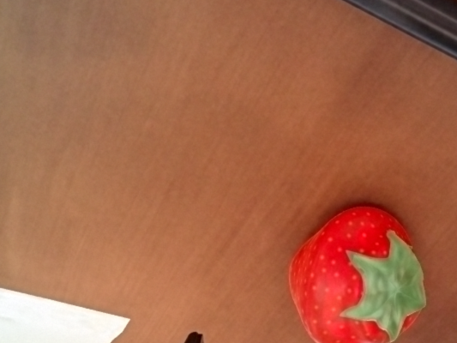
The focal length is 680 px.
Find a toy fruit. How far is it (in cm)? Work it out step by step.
Position in the image: (345, 273)
Endpoints: (325, 224), (389, 342)
Size in pixels = √((389 - 325)² + (342 - 224)²) = 134 px
Physical size ≈ 3.7 cm
Depth = focal length · physical size / size in pixels = 680 · 3.7 / 134 = 18.8 cm
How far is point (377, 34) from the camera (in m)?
0.16
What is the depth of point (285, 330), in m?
0.25
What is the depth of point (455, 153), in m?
0.19
